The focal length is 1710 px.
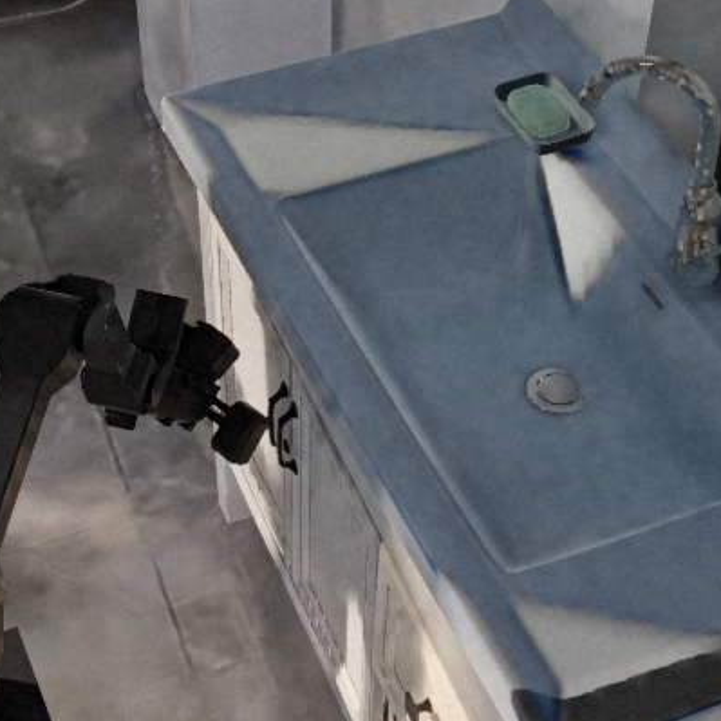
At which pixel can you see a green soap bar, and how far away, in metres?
(544,118), 2.043 metres

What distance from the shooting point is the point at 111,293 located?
157.2cm

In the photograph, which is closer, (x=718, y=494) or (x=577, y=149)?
(x=718, y=494)

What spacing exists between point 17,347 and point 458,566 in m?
0.456

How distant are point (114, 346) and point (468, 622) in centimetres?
42.5

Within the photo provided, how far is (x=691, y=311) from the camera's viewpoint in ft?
6.085

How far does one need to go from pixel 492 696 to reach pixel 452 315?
611 millimetres

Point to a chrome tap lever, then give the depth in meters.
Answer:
(698,257), 1.802 meters

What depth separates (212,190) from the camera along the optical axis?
6.476 feet

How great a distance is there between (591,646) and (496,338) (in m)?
0.550

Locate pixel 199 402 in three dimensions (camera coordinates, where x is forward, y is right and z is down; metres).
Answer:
(1.851, -0.174, 0.045)

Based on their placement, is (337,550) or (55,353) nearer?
(55,353)

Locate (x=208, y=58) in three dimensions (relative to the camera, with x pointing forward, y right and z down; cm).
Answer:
(300.6, -26.7, -53.2)

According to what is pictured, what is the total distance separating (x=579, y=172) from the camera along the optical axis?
2017mm

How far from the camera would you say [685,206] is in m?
1.834

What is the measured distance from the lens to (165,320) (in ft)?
5.851

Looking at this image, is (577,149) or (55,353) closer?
(55,353)

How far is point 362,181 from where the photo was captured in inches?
79.11

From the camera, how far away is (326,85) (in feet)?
6.962
